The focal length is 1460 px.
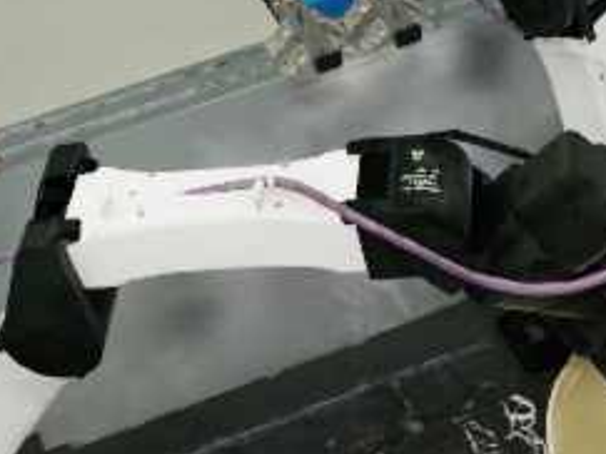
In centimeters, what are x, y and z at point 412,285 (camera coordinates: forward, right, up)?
(140.3, 10.6, -5.6)

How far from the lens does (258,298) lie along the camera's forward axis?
4.638 feet

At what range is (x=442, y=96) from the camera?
5.213ft

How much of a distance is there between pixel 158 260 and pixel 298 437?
1.414 ft

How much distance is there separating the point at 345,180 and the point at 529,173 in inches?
4.33

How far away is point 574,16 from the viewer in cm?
109.5

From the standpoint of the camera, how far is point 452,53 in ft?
5.37

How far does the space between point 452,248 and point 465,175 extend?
0.172ft

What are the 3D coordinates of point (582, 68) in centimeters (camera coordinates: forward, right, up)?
(113.5, 21.9, 12.5)

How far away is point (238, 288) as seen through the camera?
1425mm

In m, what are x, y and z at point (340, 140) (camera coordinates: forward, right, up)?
(1.556, 0.040, 0.091)

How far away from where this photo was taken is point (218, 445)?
1.30 meters

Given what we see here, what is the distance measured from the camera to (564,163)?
2.740 ft

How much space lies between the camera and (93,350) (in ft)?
3.11

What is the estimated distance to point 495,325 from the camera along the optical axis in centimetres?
135.7

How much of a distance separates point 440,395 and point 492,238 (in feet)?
1.55

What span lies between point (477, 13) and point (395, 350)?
52.0cm

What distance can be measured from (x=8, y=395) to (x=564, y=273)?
1.295ft
